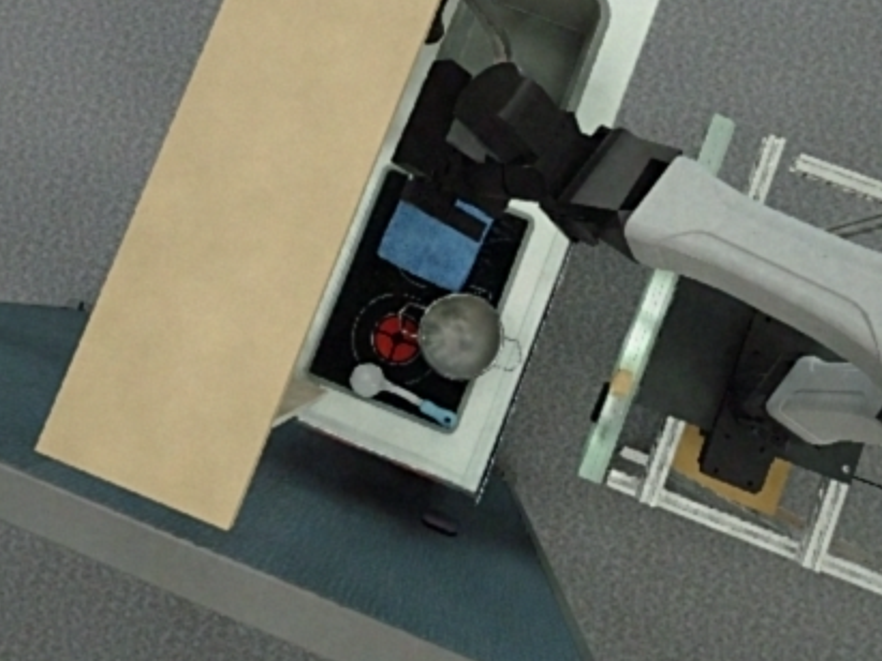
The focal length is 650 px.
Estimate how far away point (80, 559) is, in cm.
140.3
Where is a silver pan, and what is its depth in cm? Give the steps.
Position in the image: (477, 331)
Opposite edges: (450, 294), (468, 379)
Span in the image = √((468 - 450)² + (379 - 294)²) = 87 px
Actual span ≈ 9.9 cm
Distance = focal length · actual span / span in the image = 650 · 9.9 / 87 = 74.0 cm
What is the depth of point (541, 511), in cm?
137.8
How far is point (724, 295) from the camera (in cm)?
76.3
